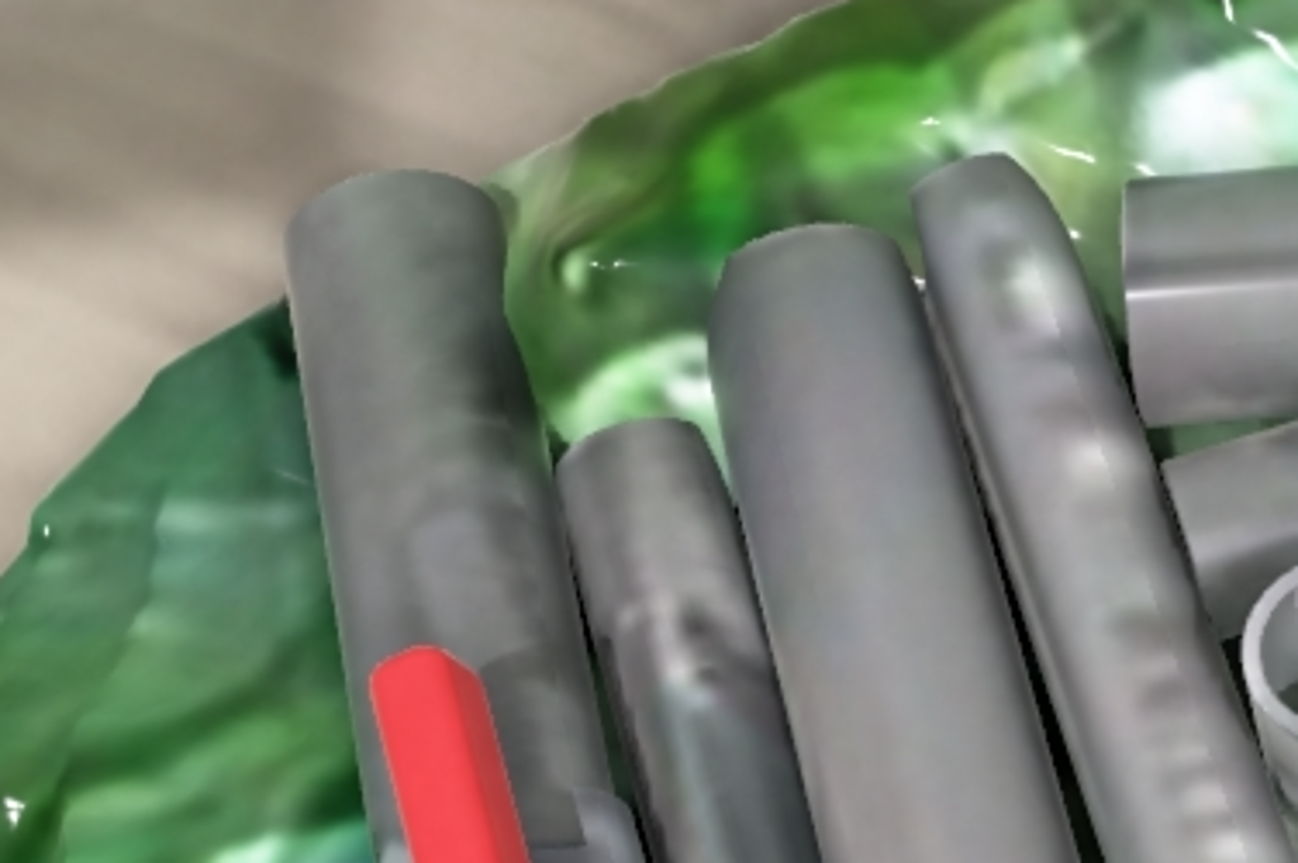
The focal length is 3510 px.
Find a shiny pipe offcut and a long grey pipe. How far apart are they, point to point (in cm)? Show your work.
Shiny pipe offcut: pixel (1071, 543), depth: about 36.1 cm
Long grey pipe: pixel (830, 415), depth: about 36.3 cm
Gap in the image plane: about 2.8 cm
Depth gap = 36.3 - 36.1 = 0.2 cm
Distance = sqrt(gap in the image plane^2 + depth gap^2) = sqrt(2.8^2 + 0.2^2) = 2.8 cm
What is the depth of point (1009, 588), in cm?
37.9
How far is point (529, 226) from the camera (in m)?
0.394
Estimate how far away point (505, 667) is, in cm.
35.6
